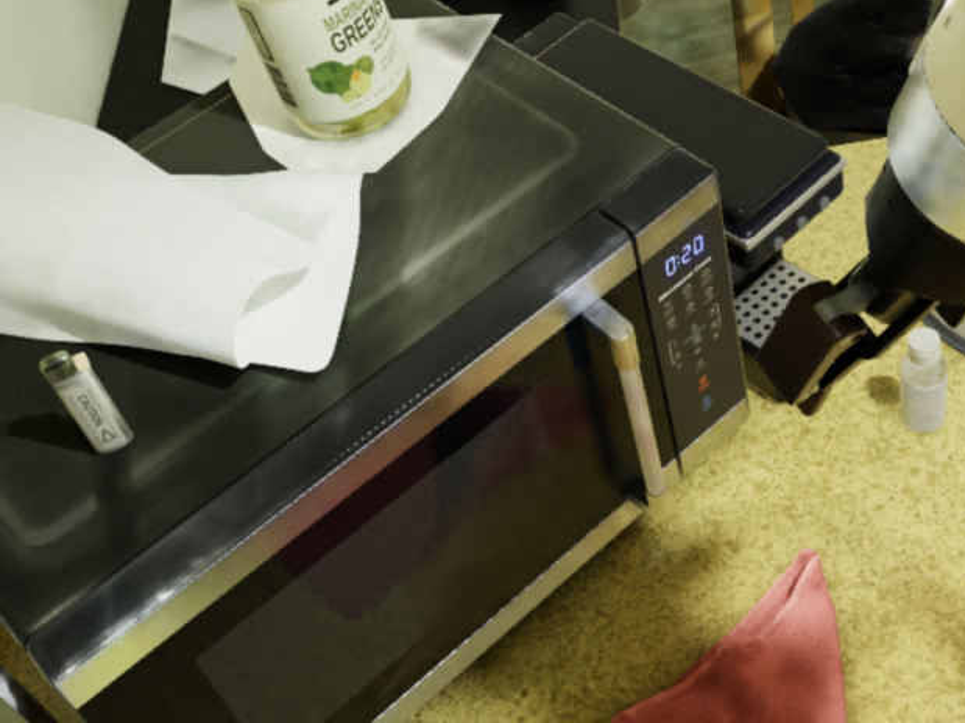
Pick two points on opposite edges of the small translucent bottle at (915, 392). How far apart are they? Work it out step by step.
Actual span ≈ 3.5 cm
Edges: (899, 392), (946, 392)
Apparent span = 946 − 899 = 47 px
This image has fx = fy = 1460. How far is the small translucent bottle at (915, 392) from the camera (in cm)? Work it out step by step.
Distance from the camera = focal length × actual span ÷ apparent span = 1460 × 3.5 ÷ 47 = 108.7 cm
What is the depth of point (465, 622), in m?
1.011
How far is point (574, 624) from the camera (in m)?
1.075
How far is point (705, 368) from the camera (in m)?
1.066
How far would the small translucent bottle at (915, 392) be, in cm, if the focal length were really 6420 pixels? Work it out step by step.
Distance from the camera = focal length × actual span ÷ apparent span = 6420 × 3.5 ÷ 47 = 478.1 cm
